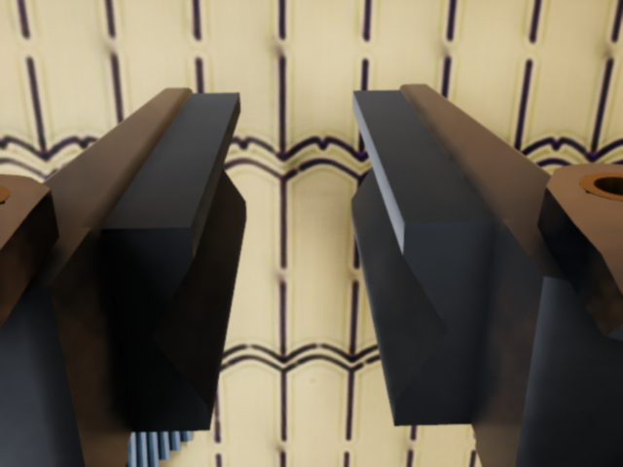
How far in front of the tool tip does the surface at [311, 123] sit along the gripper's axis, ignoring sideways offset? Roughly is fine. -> About 3cm along the axis.
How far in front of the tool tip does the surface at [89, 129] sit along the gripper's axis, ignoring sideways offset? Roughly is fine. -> About 3cm along the axis.
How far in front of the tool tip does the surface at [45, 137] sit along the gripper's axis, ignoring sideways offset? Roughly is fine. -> About 3cm along the axis.
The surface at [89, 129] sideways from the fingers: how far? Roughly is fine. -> About 4cm to the left, I think.
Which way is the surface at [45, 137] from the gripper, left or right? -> From what I can see, left.
